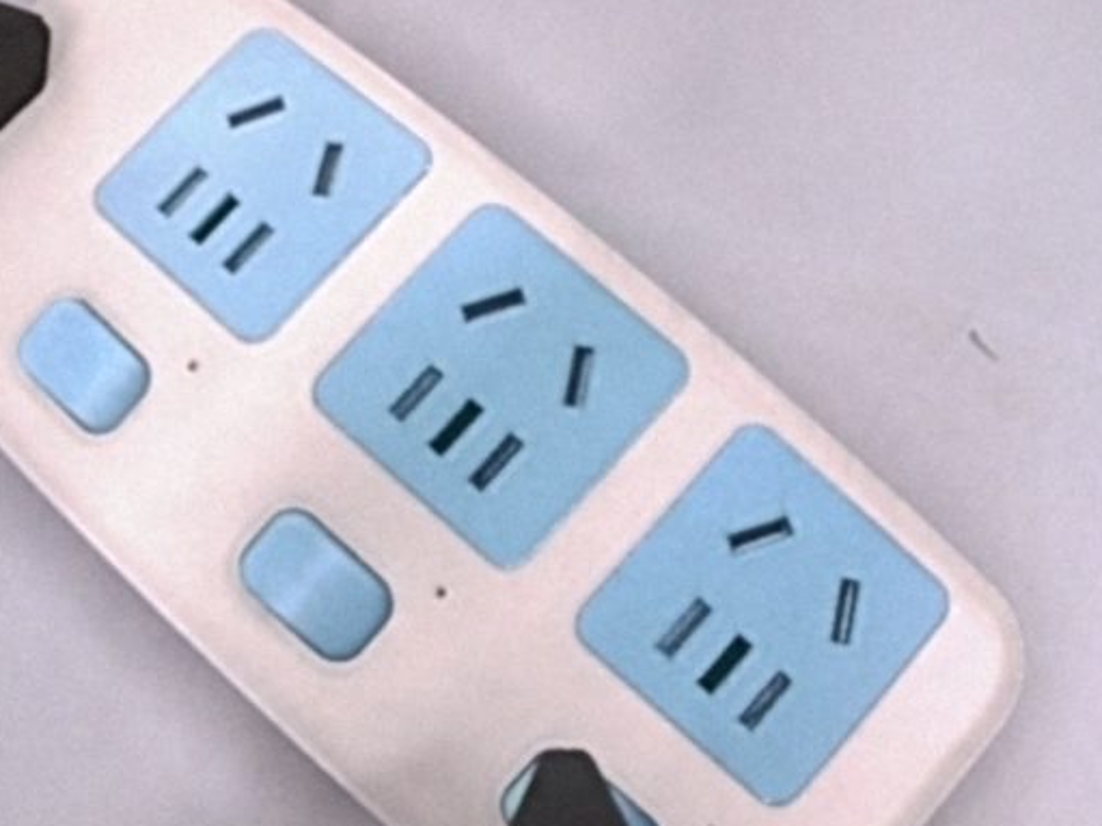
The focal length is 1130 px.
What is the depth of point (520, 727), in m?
0.128
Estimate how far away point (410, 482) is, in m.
0.131
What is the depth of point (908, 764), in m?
0.127
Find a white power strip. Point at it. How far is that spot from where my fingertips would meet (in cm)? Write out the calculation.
Where the fingertips would meet: pixel (565, 793), depth: about 11.0 cm
White power strip: pixel (354, 464), depth: about 13.1 cm
Ahead = object depth - fingertip depth = 13.1 - 11.0 = 2.1 cm
Right of the fingertips: about -2.4 cm
Down from the fingertips: about -3.4 cm
Total distance = sqrt(ahead^2 + right^2 + down^2) = sqrt(2.1^2 + (-2.4)^2 + (-3.4)^2) = 4.7 cm
